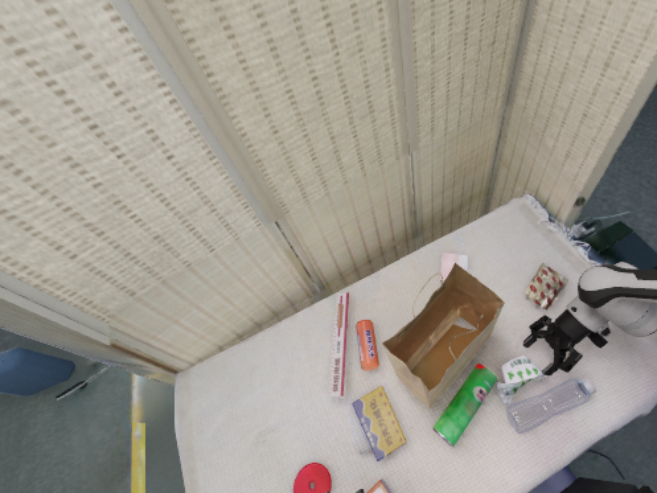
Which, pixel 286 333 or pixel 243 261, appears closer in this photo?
pixel 243 261

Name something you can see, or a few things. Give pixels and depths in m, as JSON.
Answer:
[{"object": "green chip canister", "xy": [458, 407], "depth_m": 0.790}, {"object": "brown paper bag", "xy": [439, 346], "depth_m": 0.938}, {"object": "long white box", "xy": [340, 385], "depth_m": 0.929}]

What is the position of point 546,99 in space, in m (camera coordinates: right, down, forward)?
(0.749, -0.498, 0.959)

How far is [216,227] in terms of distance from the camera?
0.864 meters

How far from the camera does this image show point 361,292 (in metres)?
1.103

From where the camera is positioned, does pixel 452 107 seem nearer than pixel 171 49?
No

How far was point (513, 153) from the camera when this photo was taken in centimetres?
122.6

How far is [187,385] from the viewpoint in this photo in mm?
1103

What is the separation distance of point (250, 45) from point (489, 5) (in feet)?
2.217

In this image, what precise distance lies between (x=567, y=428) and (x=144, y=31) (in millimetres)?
1205

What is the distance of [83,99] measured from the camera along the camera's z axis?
1.924 feet

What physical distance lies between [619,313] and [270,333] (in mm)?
949

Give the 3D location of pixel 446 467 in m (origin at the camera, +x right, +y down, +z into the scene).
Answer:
(0.309, 0.551, 0.787)

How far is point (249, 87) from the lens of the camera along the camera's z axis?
0.680m

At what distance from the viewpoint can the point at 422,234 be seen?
1428 millimetres

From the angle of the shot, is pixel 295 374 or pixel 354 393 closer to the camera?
pixel 354 393

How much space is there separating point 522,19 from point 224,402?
1.471 metres

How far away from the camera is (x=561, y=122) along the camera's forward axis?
949mm
